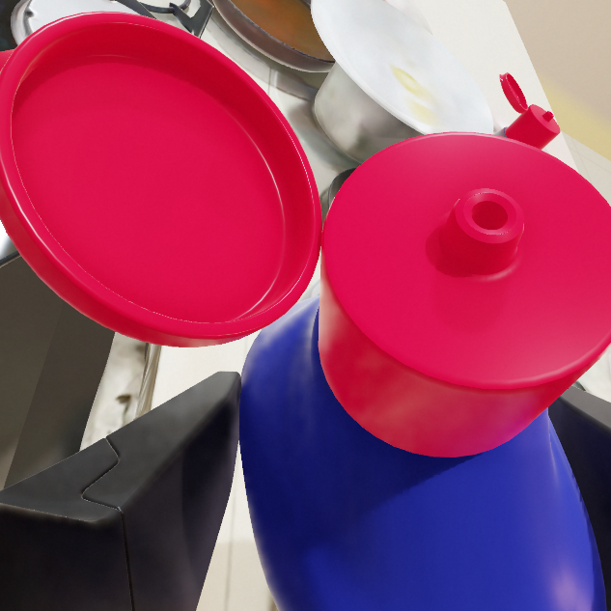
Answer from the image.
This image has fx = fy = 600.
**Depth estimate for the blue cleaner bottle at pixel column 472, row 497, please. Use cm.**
Approx. 6.3 cm

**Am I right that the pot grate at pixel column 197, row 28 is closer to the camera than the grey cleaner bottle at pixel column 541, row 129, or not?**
Nope

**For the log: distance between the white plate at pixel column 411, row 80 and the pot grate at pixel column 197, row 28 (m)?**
Approx. 0.240 m

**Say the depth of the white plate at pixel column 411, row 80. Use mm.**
Approx. 667 mm

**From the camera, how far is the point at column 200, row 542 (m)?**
Approx. 0.085 m

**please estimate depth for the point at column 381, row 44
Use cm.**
Approx. 67.8 cm

